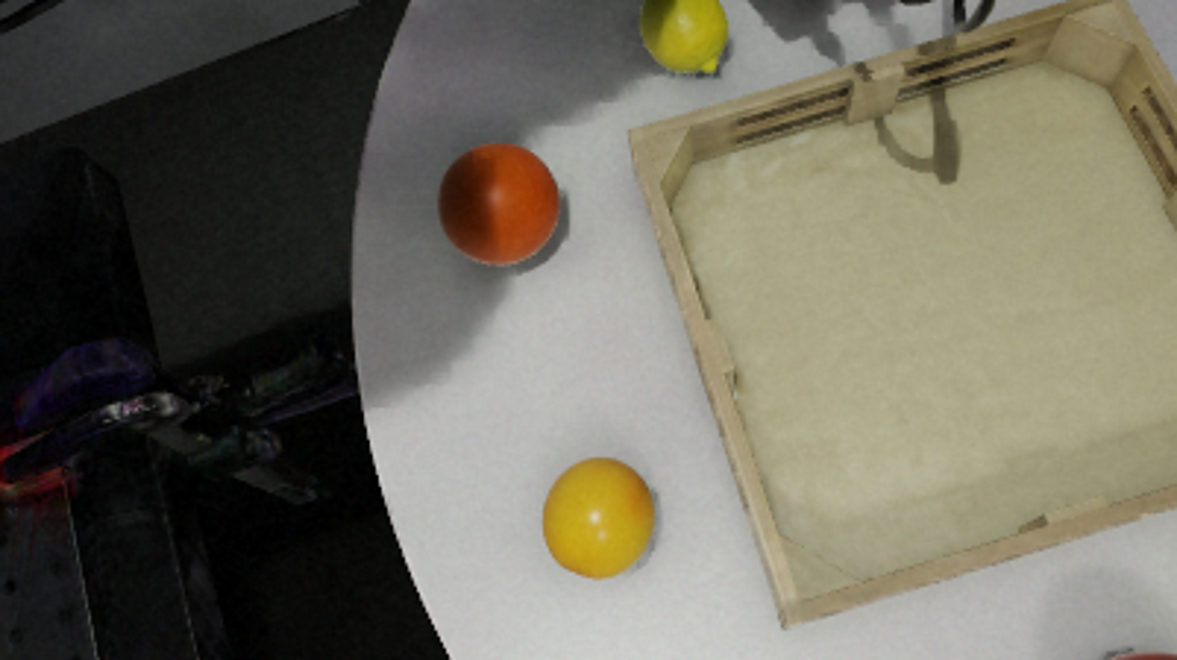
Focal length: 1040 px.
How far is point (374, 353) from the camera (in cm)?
61.5
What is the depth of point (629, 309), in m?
0.61
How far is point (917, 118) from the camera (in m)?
0.64
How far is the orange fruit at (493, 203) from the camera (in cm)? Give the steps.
Physical size ≈ 6.9 cm
Endpoints: (437, 203), (559, 203)
Size in pixels = 559 - 437 = 122 px
Distance = focal length * physical size / size in pixels = 1040 * 6.9 / 122 = 58.8 cm
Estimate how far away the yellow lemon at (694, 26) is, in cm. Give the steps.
Physical size ≈ 5.3 cm
Endpoints: (640, 26), (727, 26)
Size in pixels = 727 - 640 = 87 px
Distance = focal length * physical size / size in pixels = 1040 * 5.3 / 87 = 63.4 cm
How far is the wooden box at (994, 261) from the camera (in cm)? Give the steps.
Physical size ≈ 28.5 cm
Endpoints: (926, 41), (1081, 539)
Size in pixels = sqrt((1081 - 926)^2 + (539 - 41)^2) = 522 px
Distance = focal length * physical size / size in pixels = 1040 * 28.5 / 522 = 56.8 cm
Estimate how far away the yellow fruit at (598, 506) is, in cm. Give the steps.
Physical size ≈ 6.0 cm
Endpoints: (598, 457), (598, 580)
Size in pixels = 580 - 457 = 123 px
Distance = focal length * physical size / size in pixels = 1040 * 6.0 / 123 = 50.7 cm
